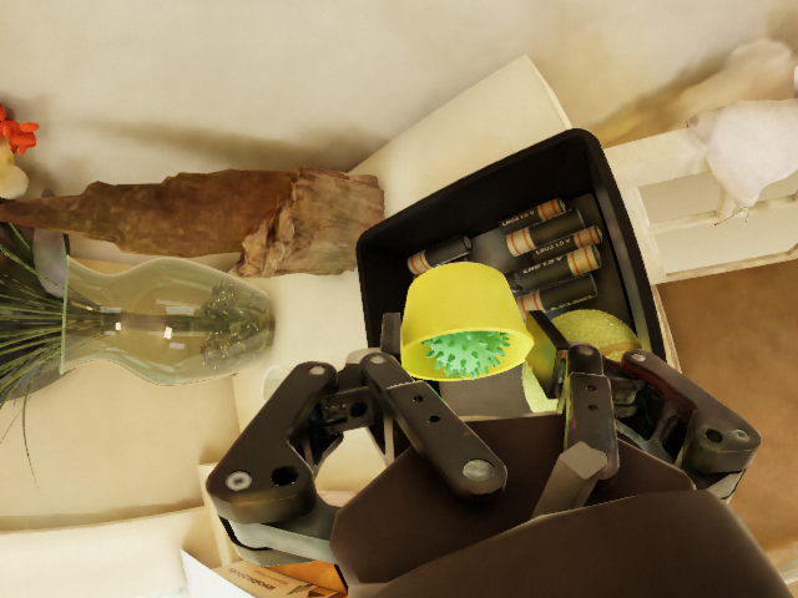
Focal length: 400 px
How far is the brown wood stump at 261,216 from the end effector fingertips? Use m.
Answer:
Approximately 0.199 m
Determine the left-right offset of the battery at 528,242 from the fingertips. Use m.
Answer:
0.050 m right
Which way is the white cloth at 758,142, left or right of the gripper jaws?
Answer:
Right
Need depth of the battery at 528,242 from the camera. Use m.
Answer:
Approximately 0.230 m
